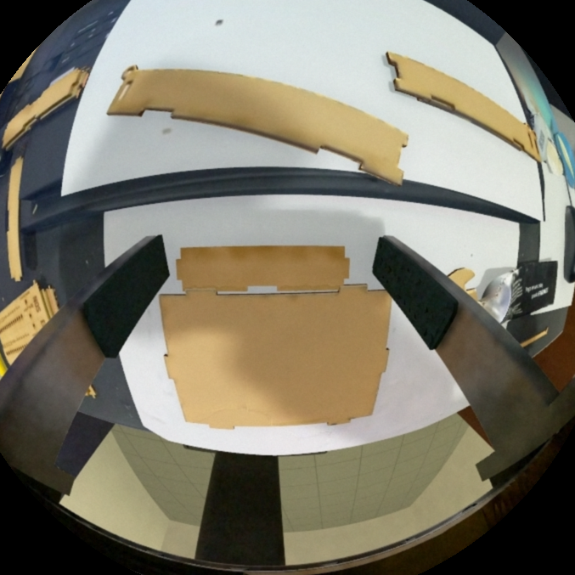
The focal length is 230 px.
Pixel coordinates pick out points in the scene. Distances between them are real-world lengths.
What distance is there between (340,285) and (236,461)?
0.477m

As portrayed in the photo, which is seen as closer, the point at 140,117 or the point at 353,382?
the point at 140,117

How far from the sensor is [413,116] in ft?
0.224

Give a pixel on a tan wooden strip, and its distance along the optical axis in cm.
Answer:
(211, 267), 10.2 cm

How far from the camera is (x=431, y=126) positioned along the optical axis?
7.0cm

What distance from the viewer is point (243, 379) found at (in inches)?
4.49

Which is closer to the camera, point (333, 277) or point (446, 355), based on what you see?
point (446, 355)

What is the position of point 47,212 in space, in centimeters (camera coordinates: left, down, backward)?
(13.8, -4.0, -7.3)

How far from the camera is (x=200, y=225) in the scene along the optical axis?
0.326 ft

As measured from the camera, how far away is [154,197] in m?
0.082

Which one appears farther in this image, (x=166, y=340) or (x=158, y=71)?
(x=166, y=340)

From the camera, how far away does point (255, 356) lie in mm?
112

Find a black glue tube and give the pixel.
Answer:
(530,294)

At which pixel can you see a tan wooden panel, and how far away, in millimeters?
(334, 351), 114 millimeters

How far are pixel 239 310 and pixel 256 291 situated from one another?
12mm

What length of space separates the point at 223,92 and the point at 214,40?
0.039 m

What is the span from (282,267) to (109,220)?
9.8 cm

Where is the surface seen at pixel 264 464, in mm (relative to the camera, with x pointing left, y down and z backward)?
(44, 372, -380)

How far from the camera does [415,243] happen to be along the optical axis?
11.0cm

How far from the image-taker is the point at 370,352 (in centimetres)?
11.7
